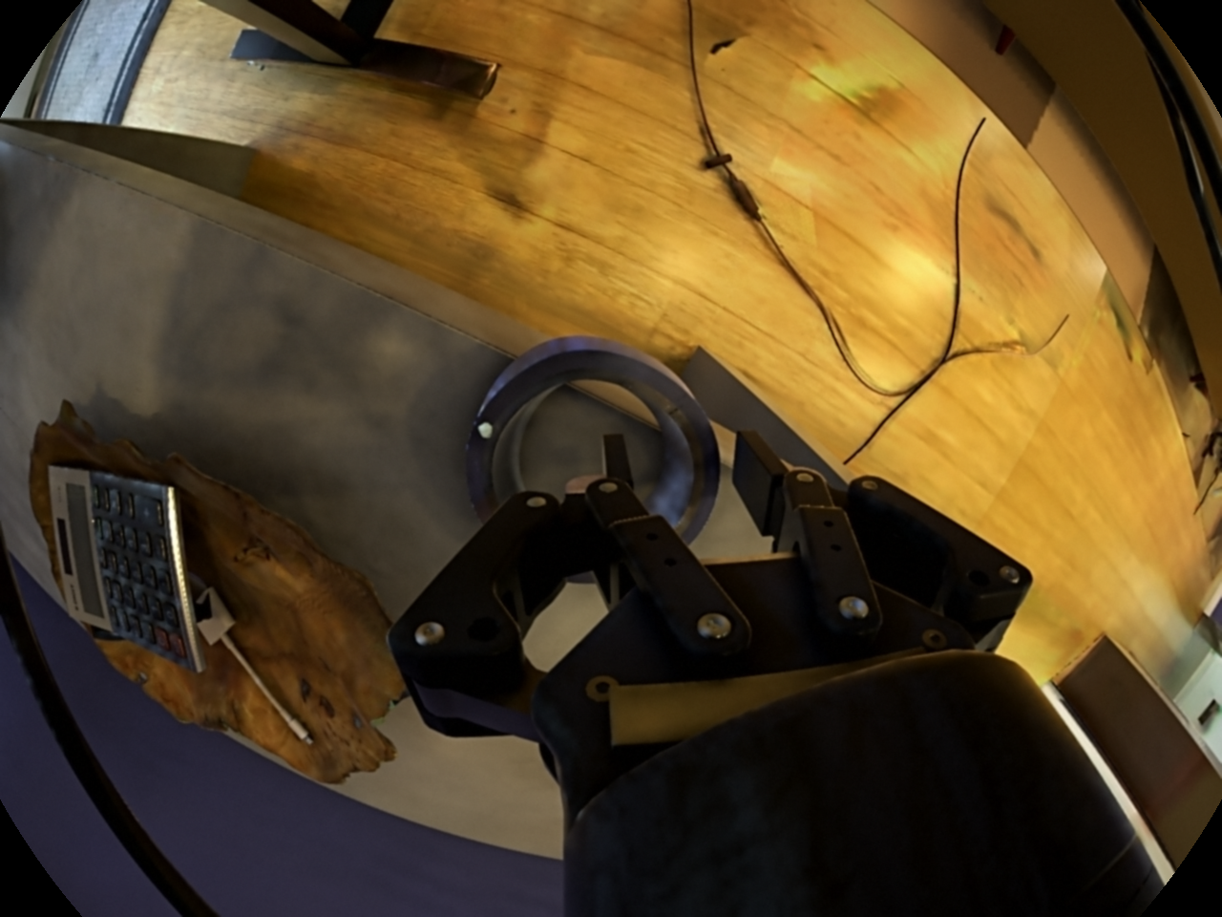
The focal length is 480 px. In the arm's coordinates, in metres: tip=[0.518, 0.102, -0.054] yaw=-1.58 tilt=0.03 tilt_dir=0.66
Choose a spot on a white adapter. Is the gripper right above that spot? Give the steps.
White adapter: pixel (209, 627)
Spot straight below the gripper: (671, 436)
Gap right in the picture ≈ -0.278 m
Gap up in the picture ≈ -0.110 m
Picture right, in the arm's axes = (cos(yaw), sin(yaw)) = (cos(-1.58), sin(-1.58)) = (-0.009, -1.000)
Picture up, in the arm's axes = (-sin(yaw), cos(yaw)) = (1.000, -0.009)
Move = gap right · picture right + gap up · picture up = -0.278 · (-0.009, -1.000) + (-0.110) · (1.000, -0.009) = (-0.107, 0.279) m
Target = tip + move = (0.518, 0.102) + (-0.107, 0.279) = (0.411, 0.381) m
Length of the move = √((-0.107)² + 0.279²) = 0.299 m
Lined up (within 0.02 m)? 0.299 ≥ 0.02, so no
